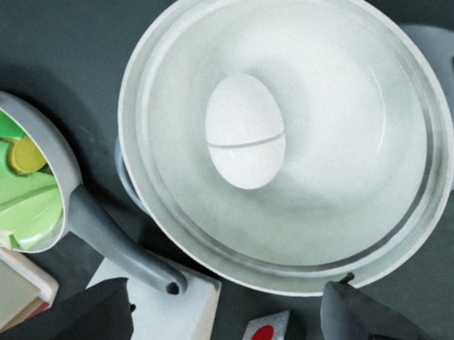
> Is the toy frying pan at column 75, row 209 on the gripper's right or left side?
left
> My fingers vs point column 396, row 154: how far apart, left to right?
2.8 in to the right
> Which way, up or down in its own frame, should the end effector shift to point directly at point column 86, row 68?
up
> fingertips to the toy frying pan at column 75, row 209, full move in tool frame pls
4.1 in to the left, 0.7 in down and 4.3 in forward
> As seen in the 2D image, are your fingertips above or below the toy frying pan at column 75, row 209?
below
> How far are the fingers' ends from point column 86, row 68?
~6.6 in
